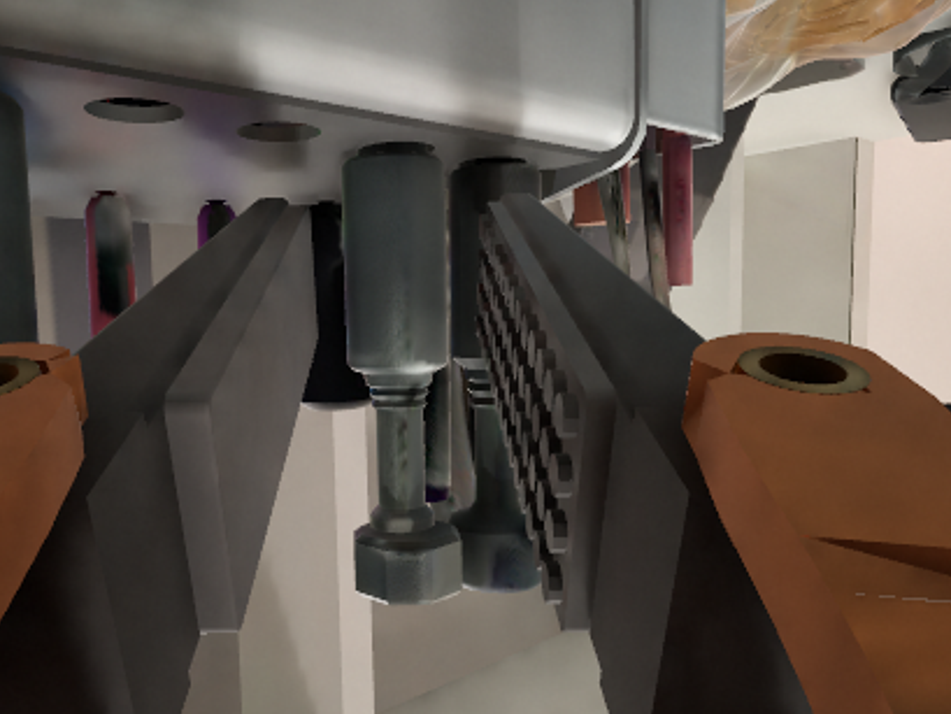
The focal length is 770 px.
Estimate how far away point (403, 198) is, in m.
0.11
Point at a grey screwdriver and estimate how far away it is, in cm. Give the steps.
Location: (410, 203)
Opposite edges: (393, 141), (409, 604)
Span in the image = sqrt((409 - 393)^2 + (604 - 141)^2) = 463 px
Physical span: about 6.7 cm
Distance = focal length * physical span / span in the image = 770 * 6.7 / 463 = 11.1 cm
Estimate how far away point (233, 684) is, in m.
0.36
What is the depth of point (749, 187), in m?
0.59
